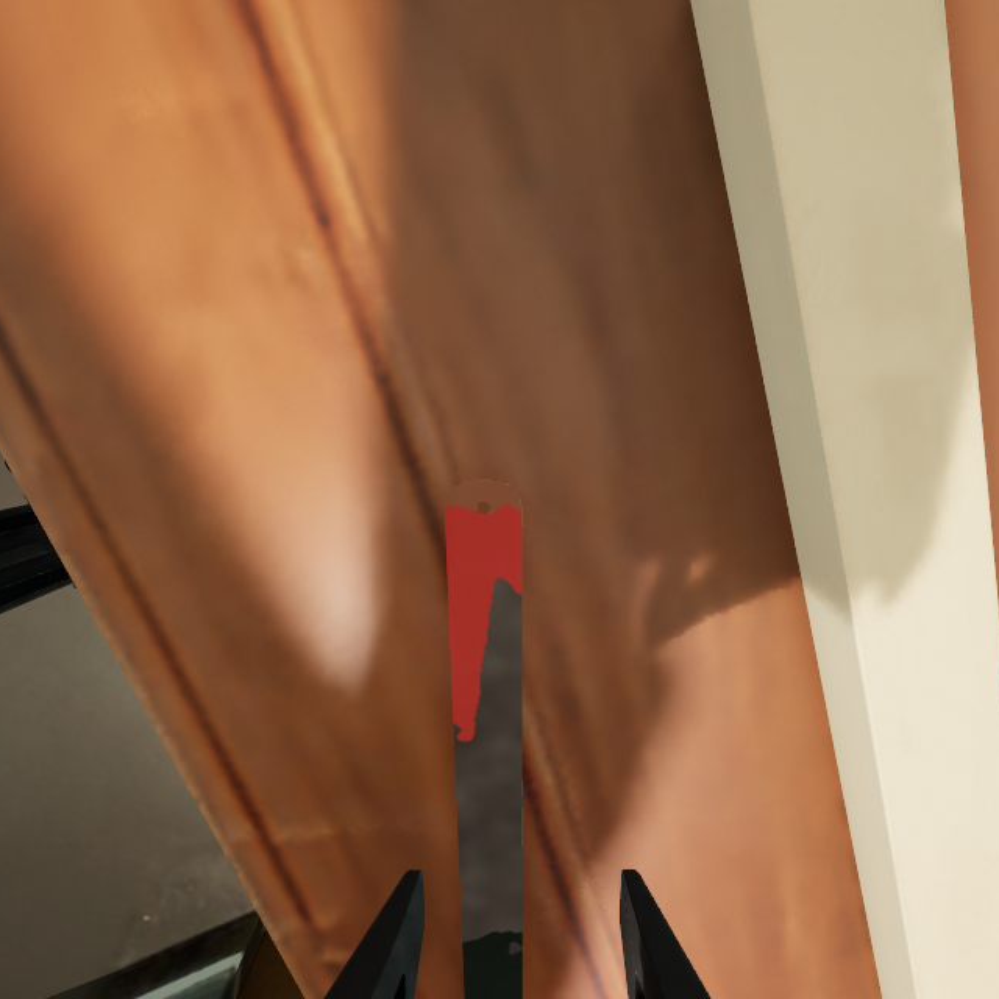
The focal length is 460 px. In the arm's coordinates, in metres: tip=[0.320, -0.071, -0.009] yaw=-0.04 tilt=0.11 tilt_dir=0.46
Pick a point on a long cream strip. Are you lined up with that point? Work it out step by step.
Long cream strip: pixel (873, 562)
Where the gripper would land: (511, 738)
Error right in the image: about 0.082 m
Error up in the image: about 0.065 m
Image right, in the arm's axes = (cos(yaw), sin(yaw)) = (cos(-0.04), sin(-0.04)) = (0.999, -0.040)
Image up, in the arm's axes = (-sin(yaw), cos(yaw)) = (0.040, 0.999)
Move = error right * image right + error up * image up = 0.082 * (0.999, -0.040) + 0.065 * (0.040, 0.999) = (0.085, 0.062) m
Goal = tip + move = (0.320, -0.071) + (0.085, 0.062) = (0.405, -0.009) m
Distance to move = sqrt(0.085^2 + 0.062^2) = 0.105 m
Lined up (within 0.02 m)? 0.105 >= 0.02, so no
